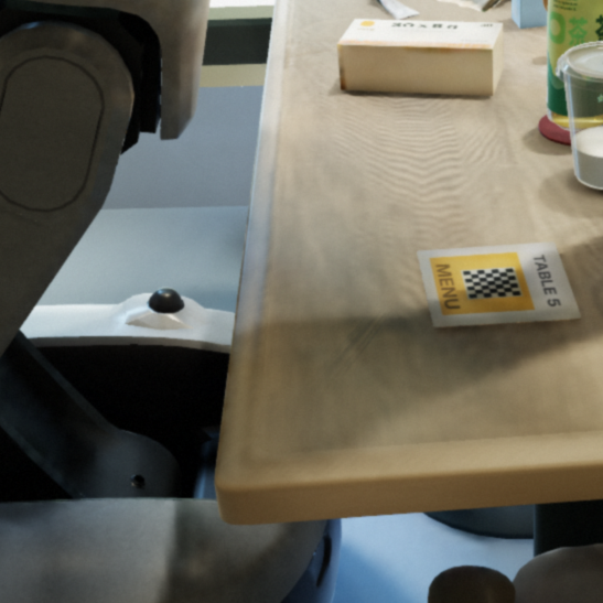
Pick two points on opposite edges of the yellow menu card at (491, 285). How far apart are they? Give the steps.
Real size: about 11.0 cm
Opposite edges: (425, 290), (568, 280)
Size in the image = sqrt((568 - 425)^2 + (290 - 280)^2) = 143 px
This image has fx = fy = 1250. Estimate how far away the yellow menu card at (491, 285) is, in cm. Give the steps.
Distance from the camera = focal length * real size / size in the image = 1250 * 11.0 / 143 = 96.2 cm
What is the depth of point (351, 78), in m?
1.304
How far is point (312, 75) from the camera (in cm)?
135.5
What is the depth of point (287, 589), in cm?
132.2
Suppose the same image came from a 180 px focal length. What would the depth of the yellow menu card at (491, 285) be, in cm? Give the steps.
Distance from the camera = focal length * real size / size in the image = 180 * 11.0 / 143 = 13.8 cm
